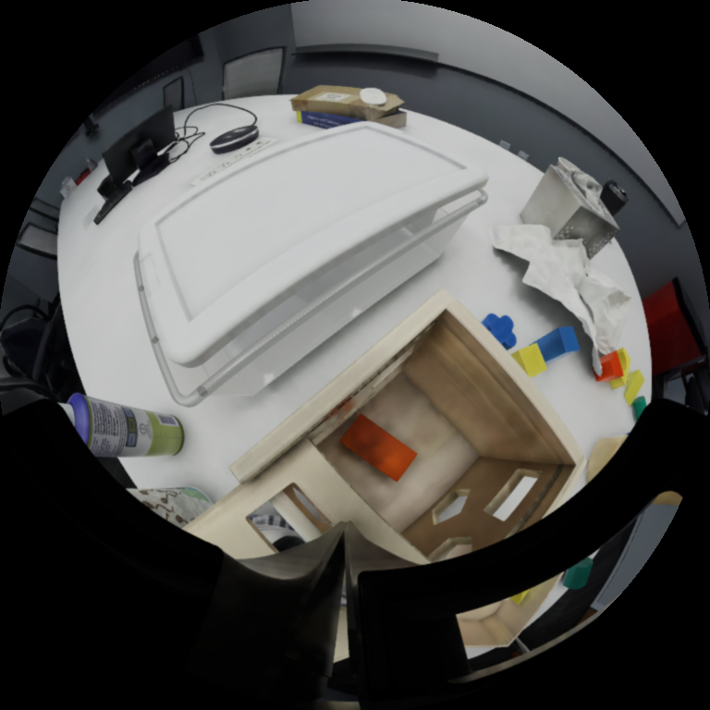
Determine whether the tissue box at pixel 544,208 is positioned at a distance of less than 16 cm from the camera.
No
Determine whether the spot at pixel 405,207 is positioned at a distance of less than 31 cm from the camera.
Yes
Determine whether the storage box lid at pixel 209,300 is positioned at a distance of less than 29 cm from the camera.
Yes
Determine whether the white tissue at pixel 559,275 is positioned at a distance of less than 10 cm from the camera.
No
